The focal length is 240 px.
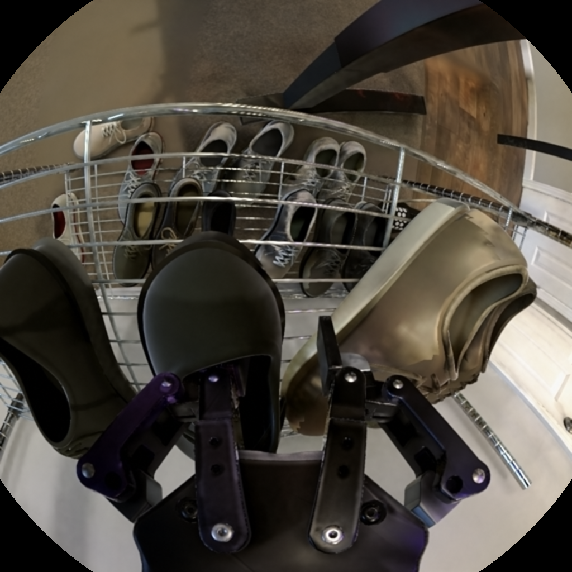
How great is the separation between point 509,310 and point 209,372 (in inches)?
12.44

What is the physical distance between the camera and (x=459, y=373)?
7.08 inches

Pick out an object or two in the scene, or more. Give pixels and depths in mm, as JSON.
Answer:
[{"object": "wire shelf", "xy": [518, 216], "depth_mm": 252}]

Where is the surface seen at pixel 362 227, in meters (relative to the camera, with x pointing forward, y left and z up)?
(0.582, -0.199, 0.151)

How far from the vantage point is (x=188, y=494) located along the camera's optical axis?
0.04m

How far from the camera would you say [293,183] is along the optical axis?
2.118ft

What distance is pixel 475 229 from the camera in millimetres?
134

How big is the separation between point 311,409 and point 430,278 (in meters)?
0.15

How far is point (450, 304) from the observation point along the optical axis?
127 millimetres

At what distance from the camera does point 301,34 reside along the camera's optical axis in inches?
17.72

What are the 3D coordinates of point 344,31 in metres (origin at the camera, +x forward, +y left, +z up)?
(0.183, -0.081, 0.348)

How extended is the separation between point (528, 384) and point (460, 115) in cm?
112.0

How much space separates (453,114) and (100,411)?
136.7 cm

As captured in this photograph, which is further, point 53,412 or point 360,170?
point 360,170

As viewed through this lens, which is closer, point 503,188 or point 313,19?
point 313,19

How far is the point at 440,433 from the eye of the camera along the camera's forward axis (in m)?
0.06

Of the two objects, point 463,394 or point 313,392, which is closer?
point 313,392

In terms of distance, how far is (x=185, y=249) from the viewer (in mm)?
120
